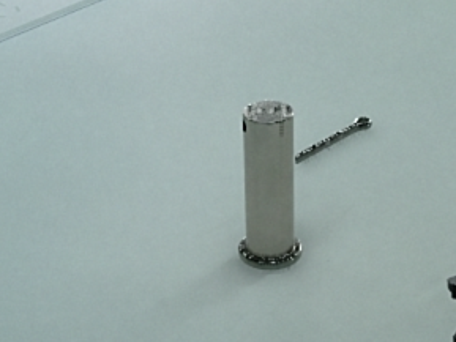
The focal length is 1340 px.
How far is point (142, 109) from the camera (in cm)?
65.9
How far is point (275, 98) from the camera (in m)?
0.67
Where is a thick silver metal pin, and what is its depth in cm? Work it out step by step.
Pixel: (264, 177)
Edges: (270, 101), (270, 269)
Apparent size = 269 - 101 = 168 px
Actual size ~ 6.7 cm
Distance = focal length * actual size / apparent size = 1340 * 6.7 / 168 = 53.4 cm
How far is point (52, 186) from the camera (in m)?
0.59
